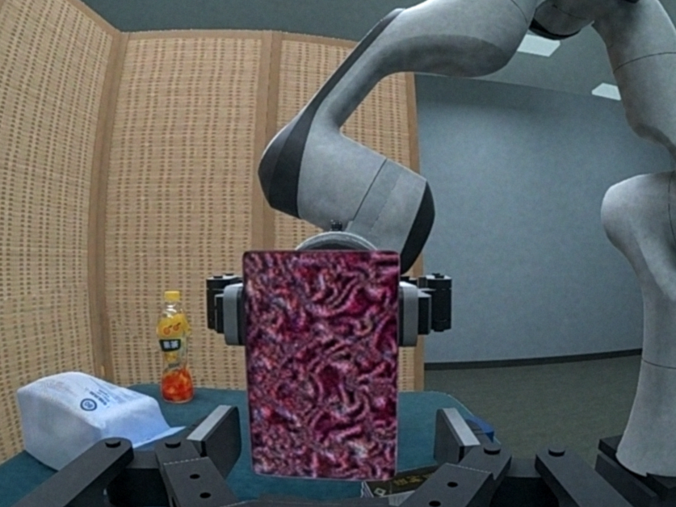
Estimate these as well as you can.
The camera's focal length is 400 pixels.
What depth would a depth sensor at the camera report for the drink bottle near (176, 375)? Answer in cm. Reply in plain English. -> The z-distance from the camera to the drink bottle near (176, 375) is 71.2 cm.
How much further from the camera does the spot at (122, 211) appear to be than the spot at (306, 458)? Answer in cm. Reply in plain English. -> Seen from the camera, the spot at (122, 211) lies further off than the spot at (306, 458) by about 88.7 cm.
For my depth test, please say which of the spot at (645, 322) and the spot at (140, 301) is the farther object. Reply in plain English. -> Of the two, the spot at (645, 322) and the spot at (140, 301), the farther is the spot at (140, 301).
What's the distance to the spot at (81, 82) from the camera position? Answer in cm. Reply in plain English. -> The depth of the spot at (81, 82) is 89.0 cm.
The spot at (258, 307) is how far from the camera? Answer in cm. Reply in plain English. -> The distance from the camera to the spot at (258, 307) comes out to 14.2 cm.
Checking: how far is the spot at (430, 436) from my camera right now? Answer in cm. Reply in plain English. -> Measured from the camera, the spot at (430, 436) is 57.5 cm away.
